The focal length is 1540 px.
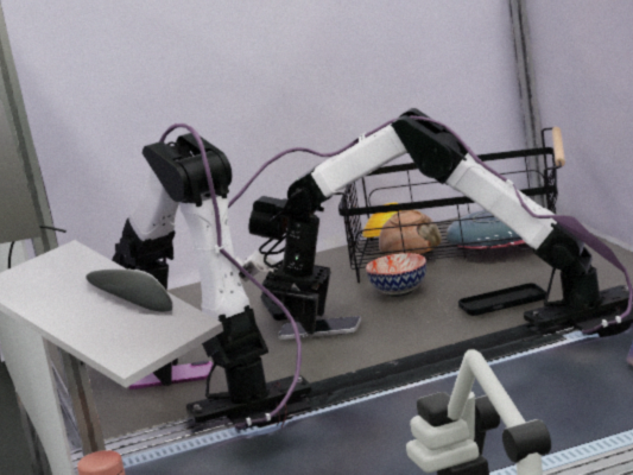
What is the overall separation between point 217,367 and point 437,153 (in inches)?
21.42

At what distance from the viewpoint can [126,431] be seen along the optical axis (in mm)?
2501

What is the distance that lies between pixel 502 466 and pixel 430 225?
3.260 feet

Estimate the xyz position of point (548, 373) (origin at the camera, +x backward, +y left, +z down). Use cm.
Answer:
(-245.4, -36.9, 21.7)

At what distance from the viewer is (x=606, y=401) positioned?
2.31m

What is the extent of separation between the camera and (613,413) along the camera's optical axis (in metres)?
2.27

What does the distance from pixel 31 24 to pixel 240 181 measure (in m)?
0.55

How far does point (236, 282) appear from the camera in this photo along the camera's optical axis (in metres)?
2.45

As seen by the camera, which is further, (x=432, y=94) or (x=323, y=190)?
(x=432, y=94)

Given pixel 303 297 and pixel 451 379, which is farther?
pixel 303 297

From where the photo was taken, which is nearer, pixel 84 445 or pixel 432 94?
pixel 84 445

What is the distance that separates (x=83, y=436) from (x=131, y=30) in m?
1.21

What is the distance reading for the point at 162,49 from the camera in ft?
10.27

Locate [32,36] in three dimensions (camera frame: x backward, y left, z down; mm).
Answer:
(-3039, 563, -400)

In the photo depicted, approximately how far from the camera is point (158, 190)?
8.170ft

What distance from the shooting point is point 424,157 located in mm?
2613

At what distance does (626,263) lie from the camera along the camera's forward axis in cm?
291.3
